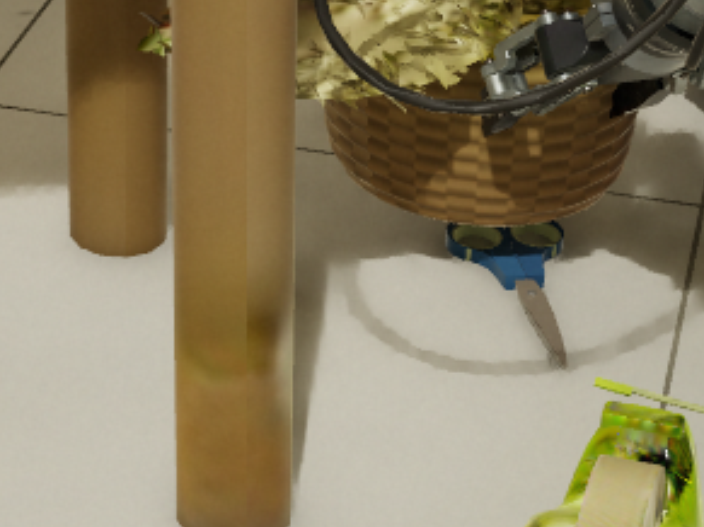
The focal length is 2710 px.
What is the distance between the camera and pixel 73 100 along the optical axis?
4.652ft

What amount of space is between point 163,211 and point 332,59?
0.198 metres

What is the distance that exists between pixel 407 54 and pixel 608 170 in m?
0.177

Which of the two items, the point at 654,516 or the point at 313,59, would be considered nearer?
the point at 654,516

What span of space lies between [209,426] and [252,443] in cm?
2.1

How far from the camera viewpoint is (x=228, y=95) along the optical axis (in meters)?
1.123

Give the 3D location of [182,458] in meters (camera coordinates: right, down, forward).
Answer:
(-0.076, 0.088, 1.221)

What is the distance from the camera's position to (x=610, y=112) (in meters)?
1.400

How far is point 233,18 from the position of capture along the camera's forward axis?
110.7cm

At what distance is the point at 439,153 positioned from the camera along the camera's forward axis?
138.6cm

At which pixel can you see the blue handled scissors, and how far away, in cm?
(509, 264), 144.9 cm

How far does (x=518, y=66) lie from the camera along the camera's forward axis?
1.312m

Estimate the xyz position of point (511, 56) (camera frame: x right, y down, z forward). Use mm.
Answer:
(77, -99, 1300)

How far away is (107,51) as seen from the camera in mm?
1389

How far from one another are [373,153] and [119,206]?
0.460 feet

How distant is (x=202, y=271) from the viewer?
3.824ft
